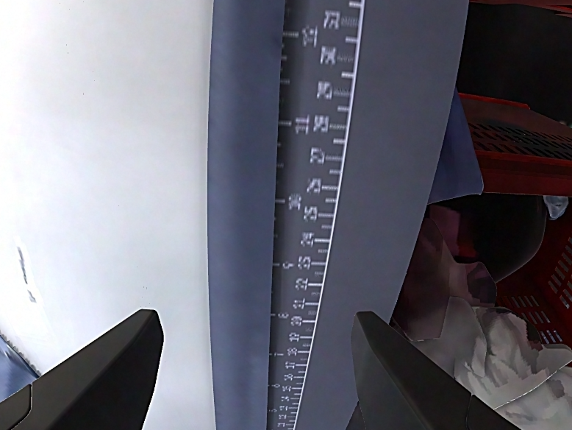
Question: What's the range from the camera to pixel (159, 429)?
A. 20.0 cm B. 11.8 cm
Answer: A. 20.0 cm

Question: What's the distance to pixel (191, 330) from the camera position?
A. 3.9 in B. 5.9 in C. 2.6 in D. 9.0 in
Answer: B. 5.9 in

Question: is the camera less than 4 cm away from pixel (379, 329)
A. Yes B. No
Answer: B. No

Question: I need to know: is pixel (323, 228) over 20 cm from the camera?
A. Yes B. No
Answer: B. No

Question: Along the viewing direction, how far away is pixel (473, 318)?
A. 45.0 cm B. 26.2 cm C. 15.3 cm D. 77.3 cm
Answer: A. 45.0 cm

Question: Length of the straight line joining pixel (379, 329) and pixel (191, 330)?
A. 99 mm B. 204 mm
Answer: A. 99 mm

